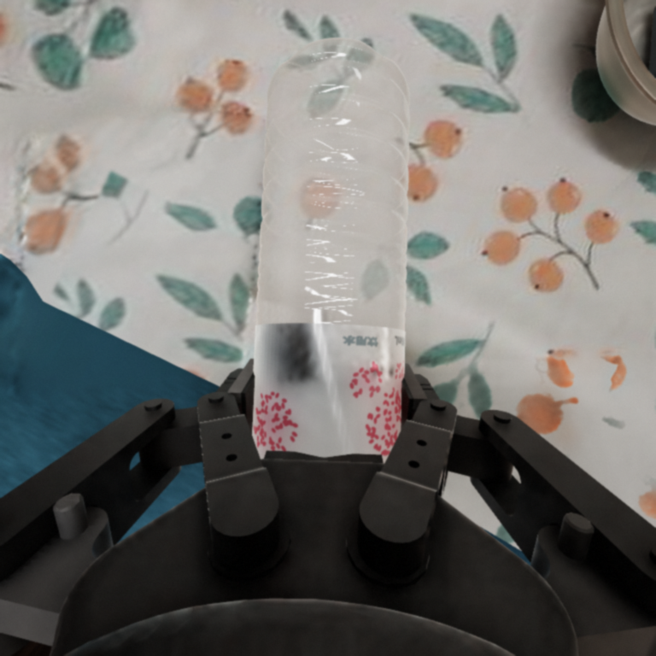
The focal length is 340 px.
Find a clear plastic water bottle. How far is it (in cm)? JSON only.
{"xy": [335, 219], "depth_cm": 11.9}
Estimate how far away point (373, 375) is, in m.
0.119
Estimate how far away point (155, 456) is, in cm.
10.6
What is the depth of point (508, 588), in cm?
5.6
